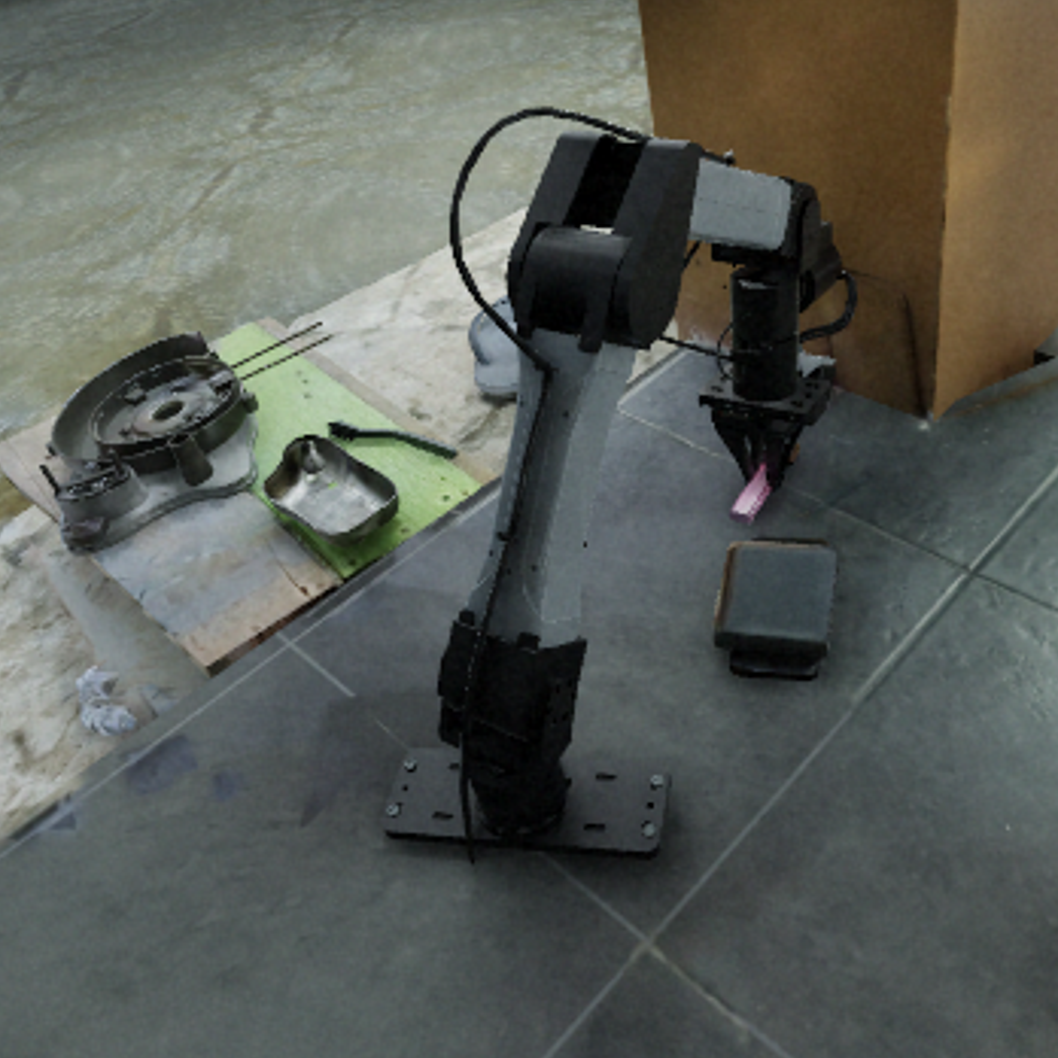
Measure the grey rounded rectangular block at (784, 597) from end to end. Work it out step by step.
Actual size ≈ 8.8 cm
Edge pixels: (720, 591), (832, 603)
Size in pixels = √((832 - 720)² + (603 - 591)²) = 113 px
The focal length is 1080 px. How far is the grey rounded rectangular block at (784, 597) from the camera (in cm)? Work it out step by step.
Depth = focal length × actual size / size in pixels = 1080 × 8.8 / 113 = 84.1 cm
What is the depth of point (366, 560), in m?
1.009
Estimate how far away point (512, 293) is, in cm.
67.9
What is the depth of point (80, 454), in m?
1.225
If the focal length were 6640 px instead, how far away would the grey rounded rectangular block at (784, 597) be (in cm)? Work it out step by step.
Depth = focal length × actual size / size in pixels = 6640 × 8.8 / 113 = 517.1 cm
